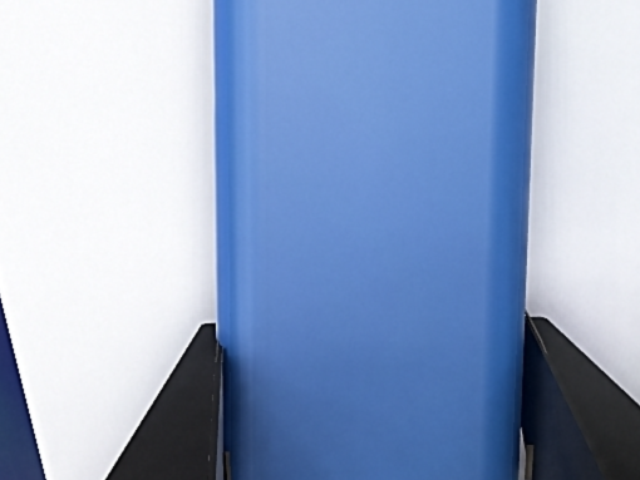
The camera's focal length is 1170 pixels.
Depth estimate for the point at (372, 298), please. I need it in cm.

Approximately 8.3 centimeters.

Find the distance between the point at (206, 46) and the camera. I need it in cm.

Approximately 10.1 centimeters.

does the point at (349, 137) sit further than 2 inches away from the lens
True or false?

True.

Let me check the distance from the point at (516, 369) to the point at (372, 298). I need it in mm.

Approximately 12 millimeters.

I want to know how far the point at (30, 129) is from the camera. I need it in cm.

Approximately 10.2 centimeters.

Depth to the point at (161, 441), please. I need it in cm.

Approximately 7.2 centimeters.

